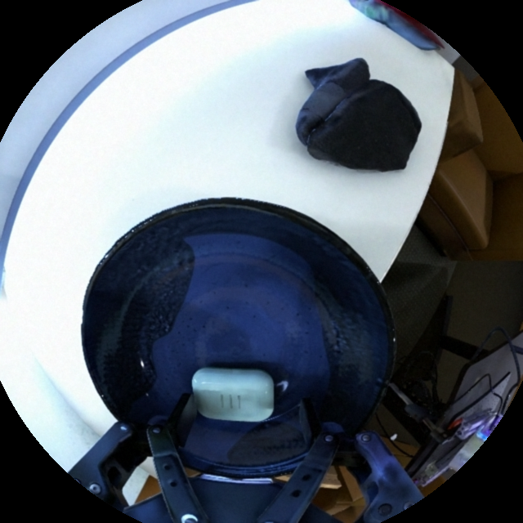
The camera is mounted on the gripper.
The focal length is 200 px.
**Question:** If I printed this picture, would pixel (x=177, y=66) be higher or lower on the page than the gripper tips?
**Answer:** higher

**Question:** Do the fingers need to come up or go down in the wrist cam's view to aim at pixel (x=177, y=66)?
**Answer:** up

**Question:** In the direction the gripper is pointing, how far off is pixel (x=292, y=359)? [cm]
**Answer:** 1.3 centimetres

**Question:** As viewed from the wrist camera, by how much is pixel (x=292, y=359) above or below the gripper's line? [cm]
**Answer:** 2.8 centimetres up

